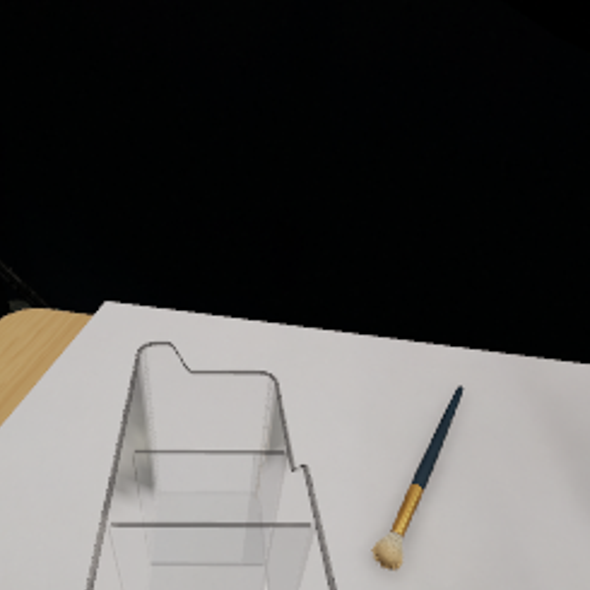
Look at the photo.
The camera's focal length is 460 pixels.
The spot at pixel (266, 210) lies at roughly 124.2 cm from the camera.
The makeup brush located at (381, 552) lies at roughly 21.6 cm from the camera.
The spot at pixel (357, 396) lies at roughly 32.8 cm from the camera.
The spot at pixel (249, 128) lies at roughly 114.1 cm from the camera.
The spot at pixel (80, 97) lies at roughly 111.4 cm from the camera.
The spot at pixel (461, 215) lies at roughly 117.5 cm from the camera.
